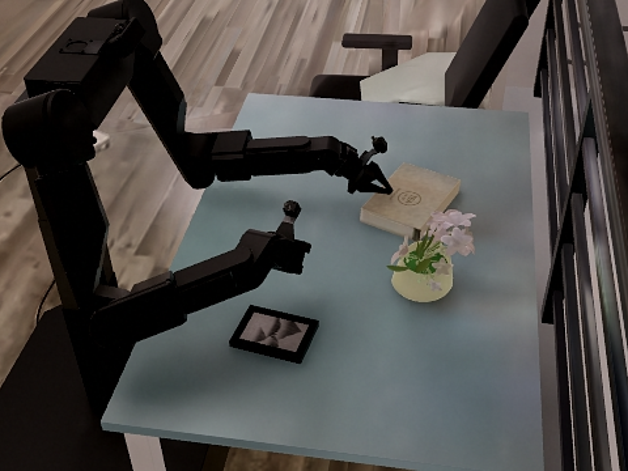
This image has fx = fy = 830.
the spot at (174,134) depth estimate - 1.9 m
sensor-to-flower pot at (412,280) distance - 1.7 m
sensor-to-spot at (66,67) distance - 1.5 m
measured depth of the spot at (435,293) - 1.7 m
